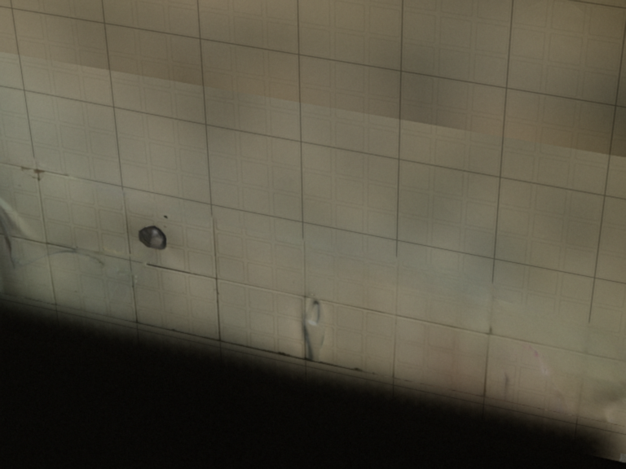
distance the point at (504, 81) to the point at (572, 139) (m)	0.13
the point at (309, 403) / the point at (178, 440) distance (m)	0.32
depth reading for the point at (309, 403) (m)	2.87
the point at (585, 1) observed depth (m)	2.22
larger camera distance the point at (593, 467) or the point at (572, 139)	point at (593, 467)
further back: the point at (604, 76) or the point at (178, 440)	point at (178, 440)
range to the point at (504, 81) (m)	2.33
